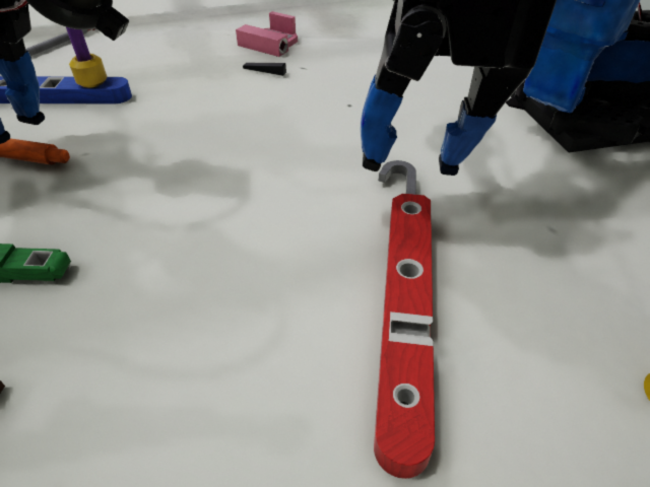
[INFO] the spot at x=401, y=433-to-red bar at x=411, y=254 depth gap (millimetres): 74
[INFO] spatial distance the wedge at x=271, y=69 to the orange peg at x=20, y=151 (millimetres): 225
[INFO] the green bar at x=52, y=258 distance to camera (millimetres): 275
